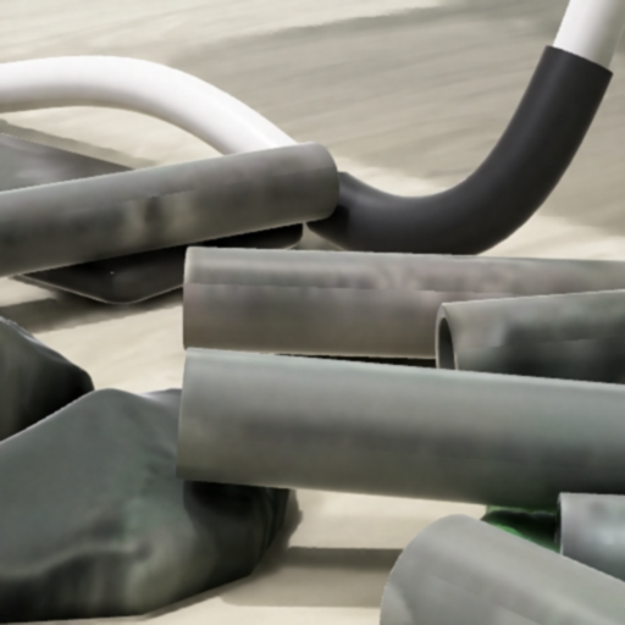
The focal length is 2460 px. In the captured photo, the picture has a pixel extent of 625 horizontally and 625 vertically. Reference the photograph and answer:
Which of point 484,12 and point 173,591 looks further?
point 484,12

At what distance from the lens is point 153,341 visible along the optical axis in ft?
1.966

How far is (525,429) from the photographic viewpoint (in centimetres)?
46.4

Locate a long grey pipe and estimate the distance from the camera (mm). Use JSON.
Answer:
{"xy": [291, 402], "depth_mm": 464}

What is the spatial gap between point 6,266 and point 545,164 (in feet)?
0.456

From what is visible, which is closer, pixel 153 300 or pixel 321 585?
pixel 321 585

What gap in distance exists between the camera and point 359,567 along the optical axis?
0.481 m

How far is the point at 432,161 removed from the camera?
758 millimetres

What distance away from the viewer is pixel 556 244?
68.2 centimetres

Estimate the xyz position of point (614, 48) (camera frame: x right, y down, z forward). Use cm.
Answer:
(7.7, -6.8, 63.0)

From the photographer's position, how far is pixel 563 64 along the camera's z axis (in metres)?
0.624

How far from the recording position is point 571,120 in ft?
2.050

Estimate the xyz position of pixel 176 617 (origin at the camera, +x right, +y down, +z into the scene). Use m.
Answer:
(-0.025, 0.057, 0.458)

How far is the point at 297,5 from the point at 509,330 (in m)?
0.458

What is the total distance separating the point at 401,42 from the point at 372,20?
37 mm

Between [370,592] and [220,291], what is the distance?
12.6 cm

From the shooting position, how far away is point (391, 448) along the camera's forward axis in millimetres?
463

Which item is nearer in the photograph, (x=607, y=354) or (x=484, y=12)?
(x=607, y=354)
